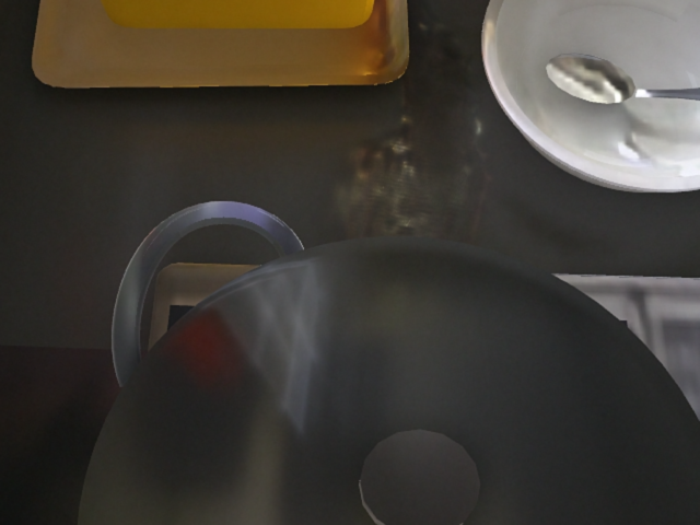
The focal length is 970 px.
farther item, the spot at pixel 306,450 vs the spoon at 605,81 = spoon at 605,81
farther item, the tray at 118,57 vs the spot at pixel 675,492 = tray at 118,57
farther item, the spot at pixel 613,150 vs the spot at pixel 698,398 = spot at pixel 613,150
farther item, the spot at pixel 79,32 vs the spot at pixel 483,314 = spot at pixel 79,32
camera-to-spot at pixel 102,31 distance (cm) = 65.2
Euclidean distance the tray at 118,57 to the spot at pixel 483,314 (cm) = 34.1
